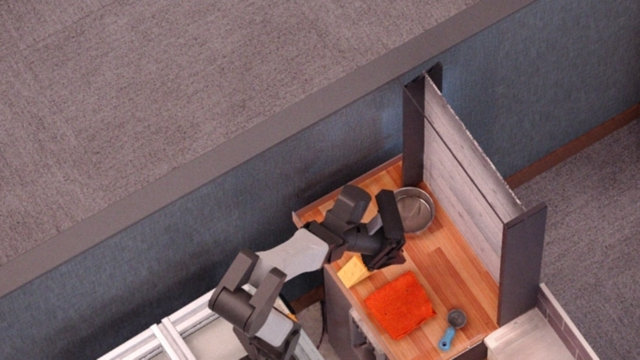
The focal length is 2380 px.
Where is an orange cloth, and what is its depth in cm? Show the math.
Pixel: (400, 304)
Edge pixels: (378, 321), (424, 291)
Span in pixels = √((424 - 378)² + (321 - 291)²) = 55 px
True span ≈ 10.6 cm
Distance from the camera = focal length × true span / span in pixels = 2380 × 10.6 / 55 = 458.7 cm
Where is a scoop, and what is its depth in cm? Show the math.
Pixel: (455, 317)
Edge pixels: (438, 348), (461, 310)
Span in pixels = √((461 - 438)² + (348 - 310)²) = 44 px
True span ≈ 8.6 cm
Distance from the camera = focal length × true span / span in pixels = 2380 × 8.6 / 44 = 465.2 cm
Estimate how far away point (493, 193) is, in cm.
425.3
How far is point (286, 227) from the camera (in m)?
4.78
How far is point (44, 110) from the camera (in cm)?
539.2
